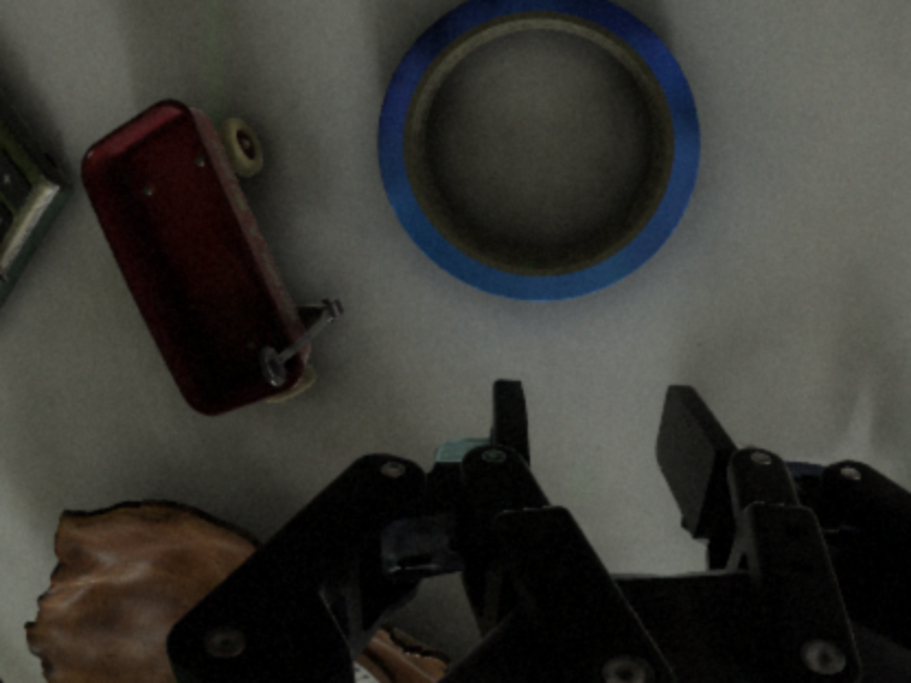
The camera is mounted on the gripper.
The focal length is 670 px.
| end effector lateral offset to the red toy wagon at column 143, row 178 (centimeters) | left: 14.4 |
| point column 456, row 406 lateral side vs the fingertips | left |
| wrist image vertical delta from the gripper's centerline to the red toy wagon at column 143, row 178 (centimeters) | up: 5.6 |
| point column 231, row 441 horizontal side vs hand | left |
| gripper-frame vertical shift to point column 231, row 441 (centimeters) | down: 5.7 |
| axial distance tip to the red toy wagon at column 143, row 178 (centimeters) | 5.9 |
